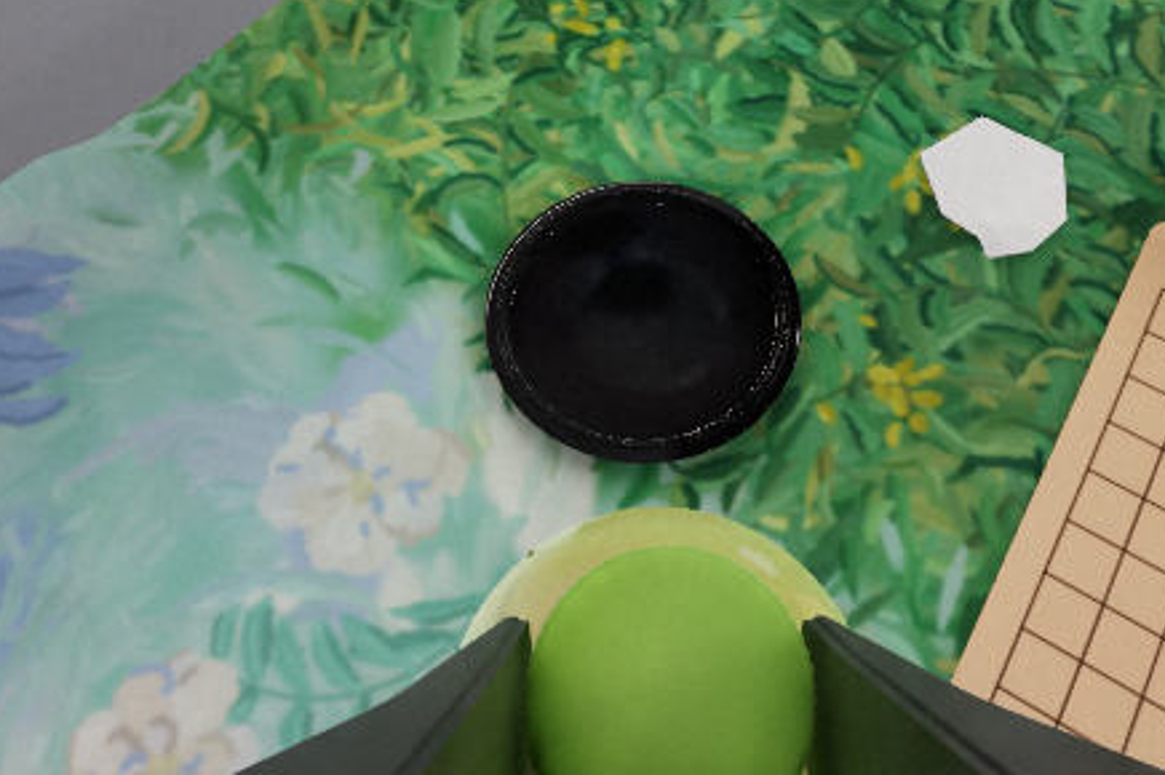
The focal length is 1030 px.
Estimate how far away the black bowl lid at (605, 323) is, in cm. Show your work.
Actual size ≈ 12.9 cm
Endpoints: (484, 323), (800, 323)
Size in pixels = 800 - 484 = 316 px
Distance from the camera = focal length · actual size / size in pixels = 1030 · 12.9 / 316 = 42.0 cm
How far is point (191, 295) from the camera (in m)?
0.44
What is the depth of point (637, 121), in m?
0.48
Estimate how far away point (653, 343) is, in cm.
42.7
